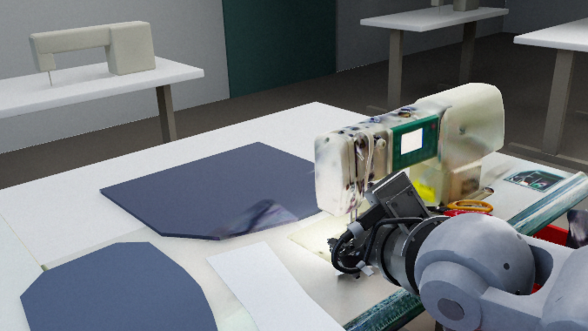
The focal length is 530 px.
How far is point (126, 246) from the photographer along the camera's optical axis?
1055 mm

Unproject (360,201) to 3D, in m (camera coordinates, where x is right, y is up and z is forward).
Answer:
(0.126, -0.068, 1.009)

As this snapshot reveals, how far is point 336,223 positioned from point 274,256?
178mm

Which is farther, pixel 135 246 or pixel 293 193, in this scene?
pixel 293 193

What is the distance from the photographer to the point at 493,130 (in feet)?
3.994

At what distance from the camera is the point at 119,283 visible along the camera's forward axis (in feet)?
3.086

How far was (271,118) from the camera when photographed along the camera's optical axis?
70.93 inches

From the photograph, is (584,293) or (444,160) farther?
(444,160)

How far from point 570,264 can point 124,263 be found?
2.634 feet

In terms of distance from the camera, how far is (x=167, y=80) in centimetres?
244.3

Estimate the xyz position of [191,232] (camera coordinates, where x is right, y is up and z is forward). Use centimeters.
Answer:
(-20.9, -13.6, 109.0)

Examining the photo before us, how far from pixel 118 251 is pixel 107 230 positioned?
4.15 inches

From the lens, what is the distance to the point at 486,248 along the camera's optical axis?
1.358 ft

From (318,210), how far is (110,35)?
165.3 cm

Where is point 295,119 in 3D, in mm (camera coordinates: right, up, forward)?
(4, 153, 1785)

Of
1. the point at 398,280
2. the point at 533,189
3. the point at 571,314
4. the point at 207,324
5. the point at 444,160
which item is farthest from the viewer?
the point at 533,189

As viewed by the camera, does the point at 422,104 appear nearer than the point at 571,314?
No

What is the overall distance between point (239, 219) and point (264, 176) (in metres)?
0.225

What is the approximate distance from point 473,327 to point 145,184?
3.395 feet

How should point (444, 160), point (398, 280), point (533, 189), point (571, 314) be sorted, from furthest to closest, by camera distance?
point (533, 189)
point (444, 160)
point (398, 280)
point (571, 314)

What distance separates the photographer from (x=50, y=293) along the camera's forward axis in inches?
36.26

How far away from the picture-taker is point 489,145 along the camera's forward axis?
1217 mm

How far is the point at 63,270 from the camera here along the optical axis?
98.5 centimetres
